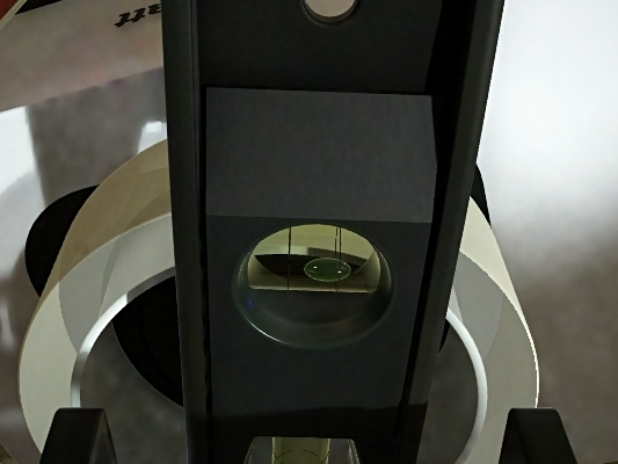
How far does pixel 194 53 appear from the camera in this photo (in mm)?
90

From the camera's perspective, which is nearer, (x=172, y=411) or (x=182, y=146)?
(x=182, y=146)

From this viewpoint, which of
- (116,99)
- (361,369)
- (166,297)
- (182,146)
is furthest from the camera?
(166,297)

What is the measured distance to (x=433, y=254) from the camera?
4.11 inches

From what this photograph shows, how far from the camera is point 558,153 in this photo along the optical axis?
14.7 centimetres

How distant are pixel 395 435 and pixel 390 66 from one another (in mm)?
62

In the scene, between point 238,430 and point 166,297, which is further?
point 166,297

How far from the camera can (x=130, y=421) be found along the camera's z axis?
0.550ft

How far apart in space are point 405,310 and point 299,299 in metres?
0.018

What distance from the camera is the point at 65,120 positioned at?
14.1 centimetres

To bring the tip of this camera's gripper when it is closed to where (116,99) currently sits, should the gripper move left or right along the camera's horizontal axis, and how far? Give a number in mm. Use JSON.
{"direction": "left", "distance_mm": 35}

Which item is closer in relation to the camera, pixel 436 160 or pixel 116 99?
pixel 436 160

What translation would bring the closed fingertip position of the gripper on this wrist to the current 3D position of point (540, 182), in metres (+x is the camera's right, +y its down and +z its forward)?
(0.046, -0.042, 0.023)

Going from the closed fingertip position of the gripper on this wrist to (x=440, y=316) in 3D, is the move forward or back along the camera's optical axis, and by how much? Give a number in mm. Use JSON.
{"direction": "back", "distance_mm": 17}

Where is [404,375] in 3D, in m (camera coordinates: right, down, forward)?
(0.015, 0.022, 0.117)

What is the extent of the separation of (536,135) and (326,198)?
2.45 inches

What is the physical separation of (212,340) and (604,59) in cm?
8.5

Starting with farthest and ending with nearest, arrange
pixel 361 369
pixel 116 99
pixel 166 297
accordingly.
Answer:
1. pixel 166 297
2. pixel 116 99
3. pixel 361 369

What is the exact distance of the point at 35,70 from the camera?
0.508 ft

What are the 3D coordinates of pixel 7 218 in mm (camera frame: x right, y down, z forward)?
(-61, -3, 154)

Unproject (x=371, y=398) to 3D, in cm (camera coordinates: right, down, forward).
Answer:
(1.0, 2.6, 12.0)

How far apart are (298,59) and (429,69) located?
0.054 feet

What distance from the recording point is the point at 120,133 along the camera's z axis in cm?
14.3

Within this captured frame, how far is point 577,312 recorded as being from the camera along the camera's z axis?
170 millimetres

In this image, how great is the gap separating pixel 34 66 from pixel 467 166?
0.332ft

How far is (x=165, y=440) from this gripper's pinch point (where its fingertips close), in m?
0.060

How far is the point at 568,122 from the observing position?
0.470 ft
